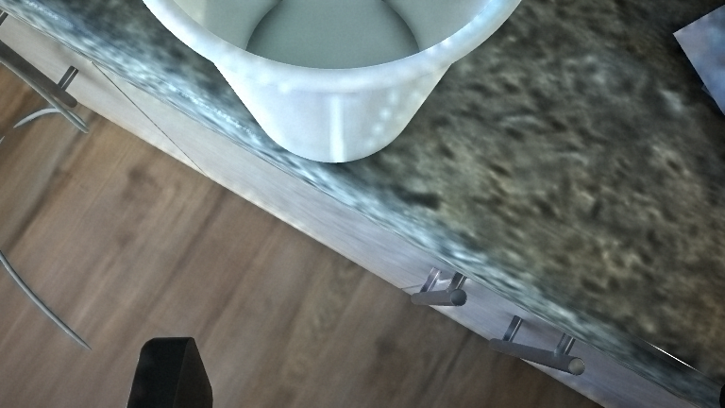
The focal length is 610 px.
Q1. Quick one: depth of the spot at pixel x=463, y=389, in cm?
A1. 104.6 centimeters

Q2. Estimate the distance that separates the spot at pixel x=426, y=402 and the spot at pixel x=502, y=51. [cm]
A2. 90.6 centimeters

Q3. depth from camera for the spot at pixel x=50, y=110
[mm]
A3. 1028 millimeters

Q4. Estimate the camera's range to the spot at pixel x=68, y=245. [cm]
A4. 105.4 centimeters

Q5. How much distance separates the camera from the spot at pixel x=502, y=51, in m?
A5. 0.227 meters

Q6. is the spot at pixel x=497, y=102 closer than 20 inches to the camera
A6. yep

